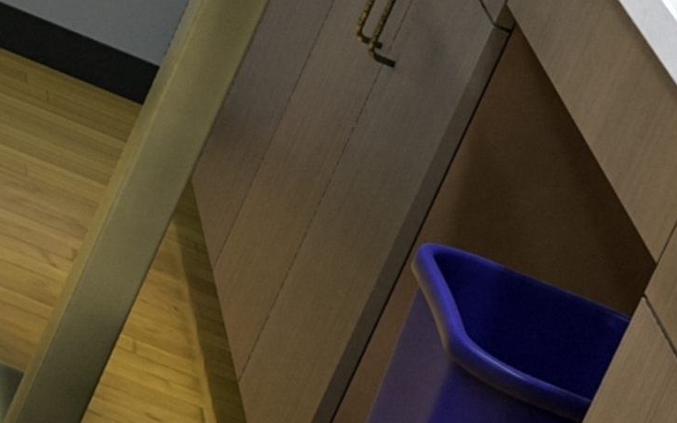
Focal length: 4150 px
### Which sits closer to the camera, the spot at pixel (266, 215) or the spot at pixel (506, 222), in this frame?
the spot at pixel (506, 222)

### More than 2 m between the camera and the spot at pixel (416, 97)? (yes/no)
yes

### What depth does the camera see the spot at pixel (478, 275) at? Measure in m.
4.01 m

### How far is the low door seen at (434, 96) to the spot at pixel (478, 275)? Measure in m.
0.43 m

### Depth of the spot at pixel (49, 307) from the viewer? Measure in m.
5.06 m

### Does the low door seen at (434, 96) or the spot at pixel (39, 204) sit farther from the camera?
the spot at pixel (39, 204)

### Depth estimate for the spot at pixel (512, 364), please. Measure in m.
4.04 m

